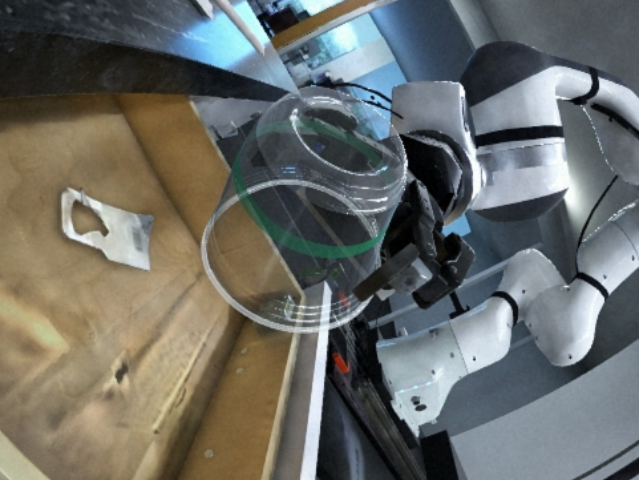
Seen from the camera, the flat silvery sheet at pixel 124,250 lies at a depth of 27 cm.
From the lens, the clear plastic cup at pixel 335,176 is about 11 cm away.
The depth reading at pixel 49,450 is 13 cm.
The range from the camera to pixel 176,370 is 27 cm.
